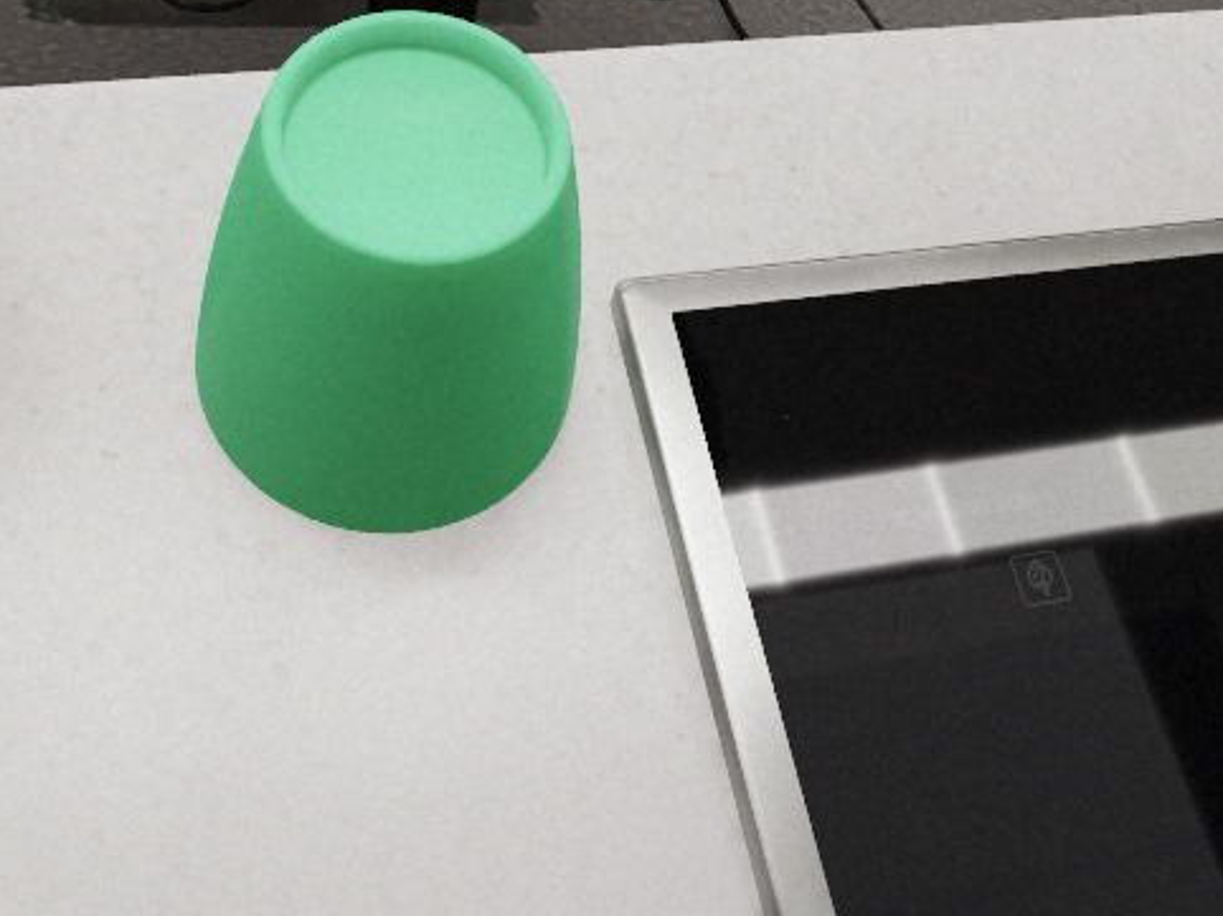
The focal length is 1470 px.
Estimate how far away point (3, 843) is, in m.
0.25
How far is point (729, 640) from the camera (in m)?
0.28
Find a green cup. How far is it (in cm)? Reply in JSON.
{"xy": [379, 219], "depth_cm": 23.5}
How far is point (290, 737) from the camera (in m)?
0.27
